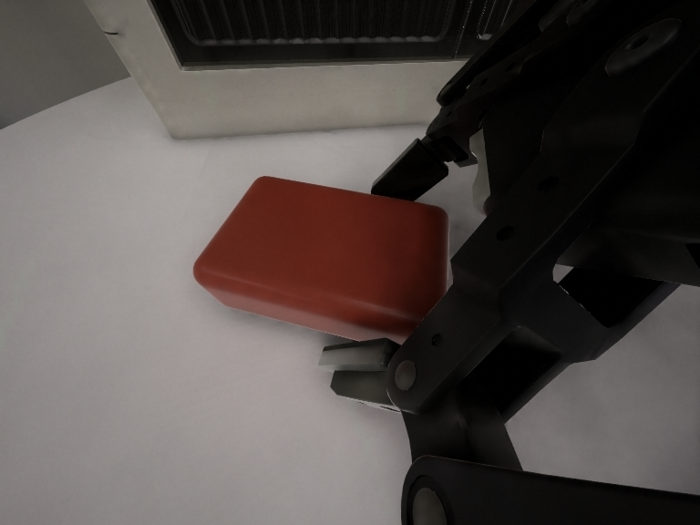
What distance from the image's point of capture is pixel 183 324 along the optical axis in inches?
4.38

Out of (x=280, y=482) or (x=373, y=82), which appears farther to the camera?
(x=373, y=82)

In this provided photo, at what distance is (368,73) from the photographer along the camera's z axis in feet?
0.572

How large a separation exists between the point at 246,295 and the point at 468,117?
10.0 centimetres

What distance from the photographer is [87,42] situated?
0.359 meters

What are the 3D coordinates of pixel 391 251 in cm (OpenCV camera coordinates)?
(1.6, -0.4, 9.1)

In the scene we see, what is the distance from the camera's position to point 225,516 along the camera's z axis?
77mm

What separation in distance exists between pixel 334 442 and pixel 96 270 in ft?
0.500

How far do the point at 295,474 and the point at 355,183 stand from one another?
6.24 inches

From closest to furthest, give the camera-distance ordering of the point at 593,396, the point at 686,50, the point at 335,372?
the point at 686,50 → the point at 335,372 → the point at 593,396

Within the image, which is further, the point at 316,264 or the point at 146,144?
the point at 146,144

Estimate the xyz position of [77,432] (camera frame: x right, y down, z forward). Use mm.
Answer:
(-104, 65, 88)

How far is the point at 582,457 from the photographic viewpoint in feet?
0.280

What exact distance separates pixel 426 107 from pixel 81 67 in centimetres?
57.0

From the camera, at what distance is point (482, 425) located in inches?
1.51

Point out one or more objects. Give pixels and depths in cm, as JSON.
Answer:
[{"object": "red rounded rectangular block", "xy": [293, 246], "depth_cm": 9.2}]

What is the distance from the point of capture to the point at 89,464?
0.083 m

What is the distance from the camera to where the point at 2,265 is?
0.128 m
